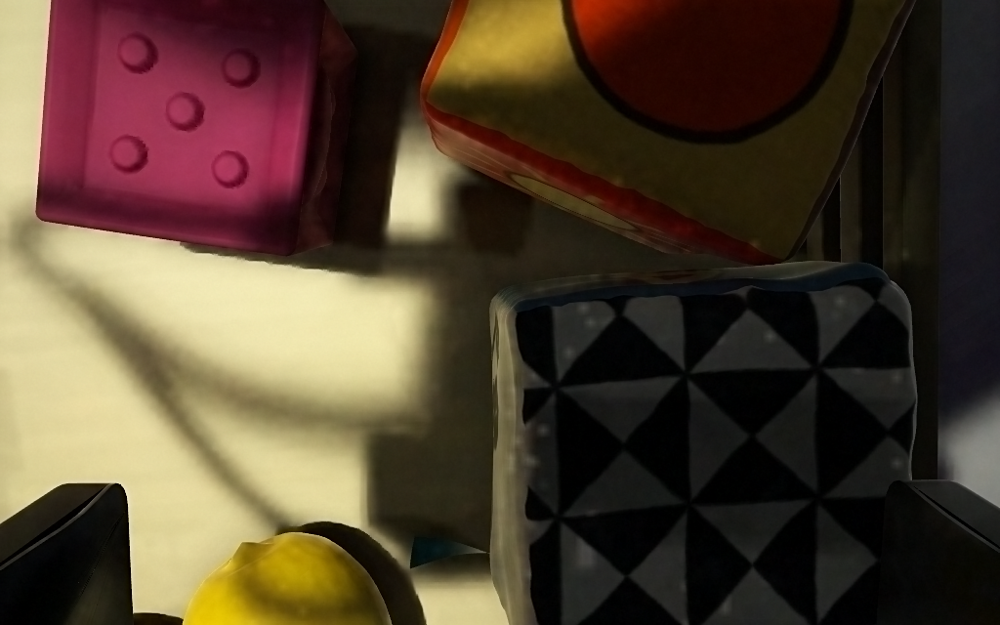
* **the spot at pixel <928, 181> offset left or right of the jaws (m; count right as positive):** 0.094
* **move to the spot at pixel <550, 553> in tool frame (m; positive means right and up and forward):** 0.008, -0.026, 0.039
* **the spot at pixel <12, 503> side relative to gripper (left/right):** left
